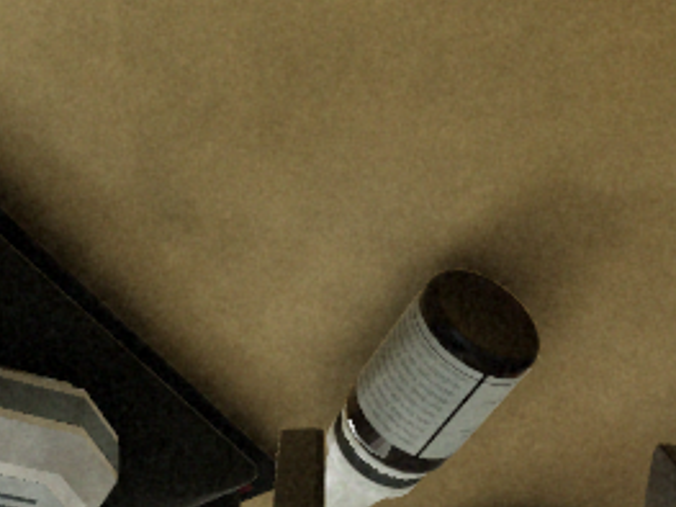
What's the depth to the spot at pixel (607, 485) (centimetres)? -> ~27 centimetres.
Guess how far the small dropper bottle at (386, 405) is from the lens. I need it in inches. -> ~8 inches.
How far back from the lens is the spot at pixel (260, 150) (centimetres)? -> ~18 centimetres.
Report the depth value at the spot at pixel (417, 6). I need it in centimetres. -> ~17 centimetres.
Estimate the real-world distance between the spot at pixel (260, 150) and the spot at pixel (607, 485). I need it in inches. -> ~6 inches.
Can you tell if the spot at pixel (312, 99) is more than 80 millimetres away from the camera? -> Yes.
